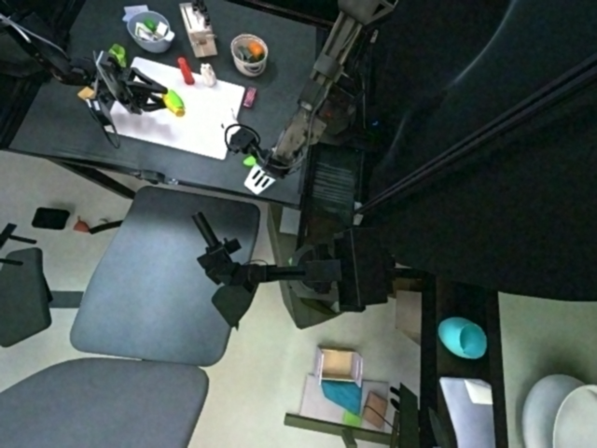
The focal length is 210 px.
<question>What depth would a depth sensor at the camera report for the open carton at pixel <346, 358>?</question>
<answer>131.7cm.</answer>
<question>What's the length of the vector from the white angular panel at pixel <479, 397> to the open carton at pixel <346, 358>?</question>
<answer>103.7cm.</answer>
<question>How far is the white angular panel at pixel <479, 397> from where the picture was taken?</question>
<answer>41.3cm.</answer>
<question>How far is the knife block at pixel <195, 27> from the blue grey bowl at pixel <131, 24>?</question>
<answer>22.6cm.</answer>
